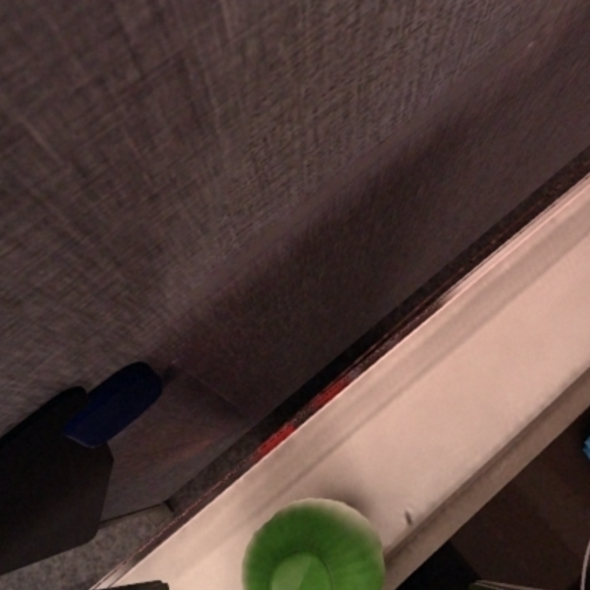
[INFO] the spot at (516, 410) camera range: 181 mm
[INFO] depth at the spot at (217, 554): 172 mm
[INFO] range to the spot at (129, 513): 643 mm
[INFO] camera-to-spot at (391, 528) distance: 172 mm
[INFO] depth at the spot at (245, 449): 800 mm
